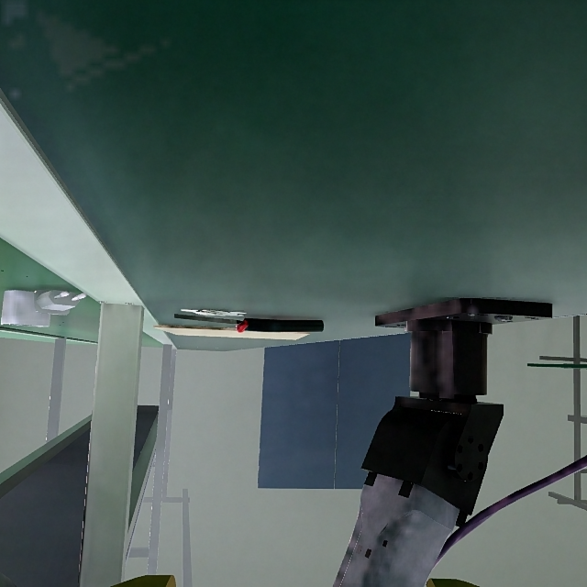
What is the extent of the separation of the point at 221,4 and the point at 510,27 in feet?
0.134

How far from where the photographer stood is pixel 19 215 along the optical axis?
208 millimetres

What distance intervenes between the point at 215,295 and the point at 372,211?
11.79 inches

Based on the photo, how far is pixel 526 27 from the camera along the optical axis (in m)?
0.085

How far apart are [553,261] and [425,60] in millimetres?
194

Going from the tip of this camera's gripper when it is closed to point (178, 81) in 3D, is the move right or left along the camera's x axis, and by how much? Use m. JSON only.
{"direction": "left", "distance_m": 0.022}

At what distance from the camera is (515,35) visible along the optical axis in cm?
8.7

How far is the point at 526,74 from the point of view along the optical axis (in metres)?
0.099

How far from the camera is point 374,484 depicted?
1.537ft

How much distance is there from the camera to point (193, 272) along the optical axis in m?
0.352

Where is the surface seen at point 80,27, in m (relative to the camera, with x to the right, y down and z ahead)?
(-0.032, -0.040, 0.091)

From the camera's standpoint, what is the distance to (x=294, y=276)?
1.139ft

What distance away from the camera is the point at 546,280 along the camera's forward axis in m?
0.317

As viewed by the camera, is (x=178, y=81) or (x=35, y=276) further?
(x=35, y=276)

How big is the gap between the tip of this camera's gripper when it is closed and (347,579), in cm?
38.4

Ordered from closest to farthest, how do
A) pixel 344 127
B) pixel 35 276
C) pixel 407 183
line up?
1. pixel 344 127
2. pixel 407 183
3. pixel 35 276

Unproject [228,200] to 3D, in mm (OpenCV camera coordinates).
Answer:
(-20, -29, 186)

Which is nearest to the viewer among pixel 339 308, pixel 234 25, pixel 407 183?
pixel 234 25

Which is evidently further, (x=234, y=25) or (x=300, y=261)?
(x=300, y=261)

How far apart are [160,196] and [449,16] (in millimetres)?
120

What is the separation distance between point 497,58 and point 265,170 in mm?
73

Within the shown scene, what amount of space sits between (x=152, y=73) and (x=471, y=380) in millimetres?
417

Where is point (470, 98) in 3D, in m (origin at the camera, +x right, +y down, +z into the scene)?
(0.032, -0.035, 0.108)

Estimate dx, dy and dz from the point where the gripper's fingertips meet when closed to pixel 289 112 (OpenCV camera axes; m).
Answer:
(-0.002, -0.081, 0.028)

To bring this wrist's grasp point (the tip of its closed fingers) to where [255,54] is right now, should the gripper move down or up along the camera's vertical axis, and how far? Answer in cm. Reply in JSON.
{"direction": "up", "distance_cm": 8.4}

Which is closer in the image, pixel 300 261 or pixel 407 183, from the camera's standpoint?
pixel 407 183

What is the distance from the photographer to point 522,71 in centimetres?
9.8
